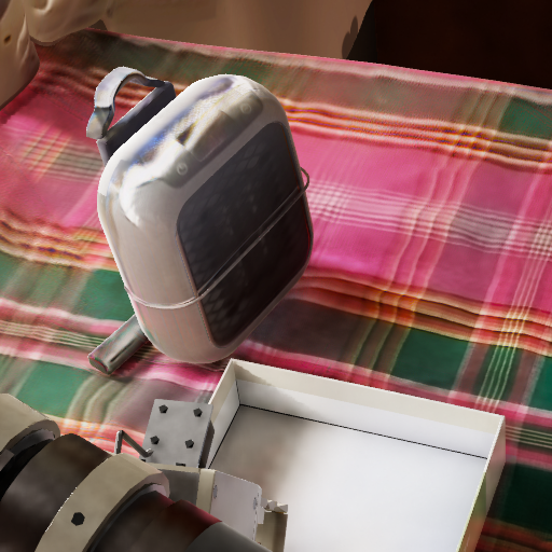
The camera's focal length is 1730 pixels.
Find the distance between the spot at pixel (453, 350) and the spot at pixel (337, 234). Answer in m. No need to be exact. Number only.
=> 0.12
Let me know the depth of the spot at pixel (414, 349). Answer in m. No need to be exact. Number only.
=> 0.97
Let me know the depth of the spot at pixel (453, 350). Answer in m. No need to be exact. Number only.
=> 0.97
How far off is the spot at pixel (424, 223) from whoever took this picture (m)? No need to be exact. Number only.
=> 1.04
From this vantage point, how far off is the spot at pixel (234, 422) (m)? No need to be exact. Number only.
=> 0.95
Camera-to-spot at pixel (337, 234) range (m)? No need to be exact. Number only.
=> 1.05
Estimate depth: the spot at pixel (242, 177). Answer in m. No need to be exact. Number only.
=> 0.93
